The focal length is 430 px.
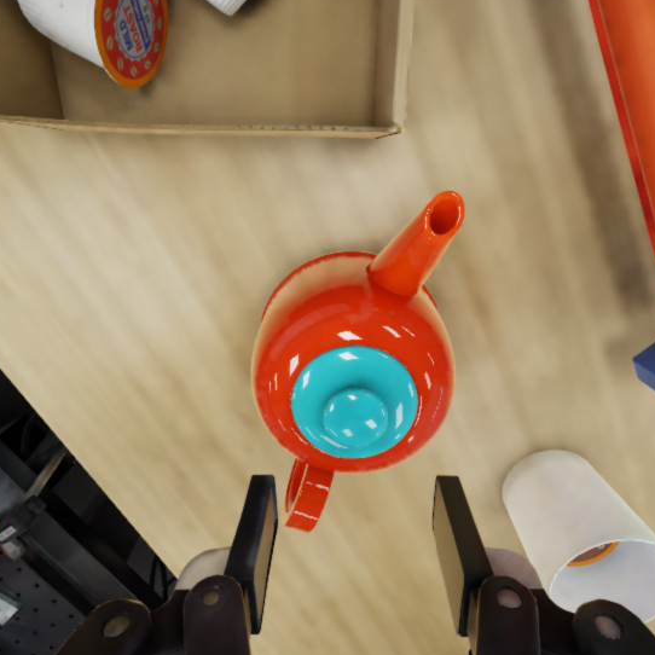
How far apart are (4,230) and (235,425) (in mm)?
180

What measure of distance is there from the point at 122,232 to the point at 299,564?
0.903 feet

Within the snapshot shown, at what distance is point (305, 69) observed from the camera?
220 millimetres

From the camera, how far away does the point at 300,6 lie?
211 mm

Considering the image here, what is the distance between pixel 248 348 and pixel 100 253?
0.102m

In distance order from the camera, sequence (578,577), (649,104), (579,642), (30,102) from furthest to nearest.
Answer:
(578,577) > (30,102) > (649,104) > (579,642)

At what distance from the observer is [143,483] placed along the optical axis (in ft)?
1.040

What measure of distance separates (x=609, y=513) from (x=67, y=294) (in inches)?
13.46

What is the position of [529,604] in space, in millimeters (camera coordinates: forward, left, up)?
(90, -43, -59)

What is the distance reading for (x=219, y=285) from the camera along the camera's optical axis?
0.264 meters

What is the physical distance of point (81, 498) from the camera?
52.91 inches

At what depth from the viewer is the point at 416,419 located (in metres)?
0.194

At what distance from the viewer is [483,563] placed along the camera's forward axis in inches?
4.06

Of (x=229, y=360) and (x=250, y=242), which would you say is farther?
(x=229, y=360)

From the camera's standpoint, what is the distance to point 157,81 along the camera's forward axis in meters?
0.224

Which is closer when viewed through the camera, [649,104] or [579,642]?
[579,642]

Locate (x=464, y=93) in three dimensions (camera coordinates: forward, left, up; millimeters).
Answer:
(224, -71, 121)

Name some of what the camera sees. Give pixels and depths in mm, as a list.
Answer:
- teal kettle lid (358,381): 184 mm
- red kettle (388,294): 190 mm
